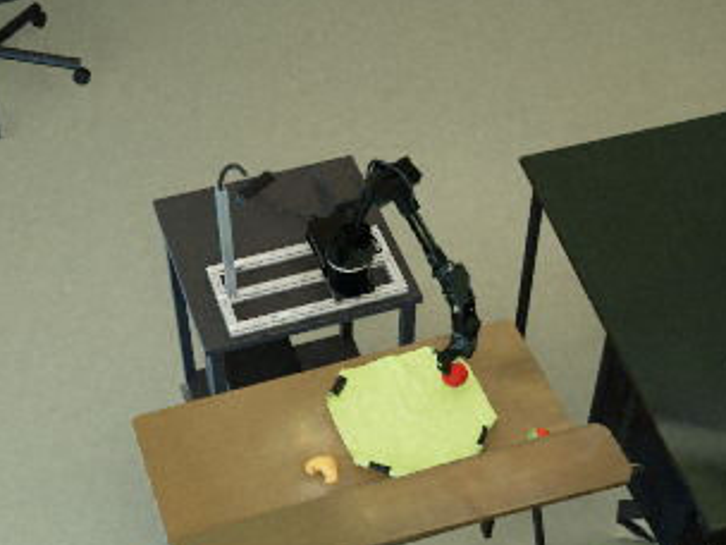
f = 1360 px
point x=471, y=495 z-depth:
2.36 meters
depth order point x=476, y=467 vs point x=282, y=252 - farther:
point x=282, y=252
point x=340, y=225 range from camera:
2.86 meters
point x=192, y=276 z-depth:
2.88 meters
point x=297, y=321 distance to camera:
2.79 meters
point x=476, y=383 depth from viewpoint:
2.70 meters
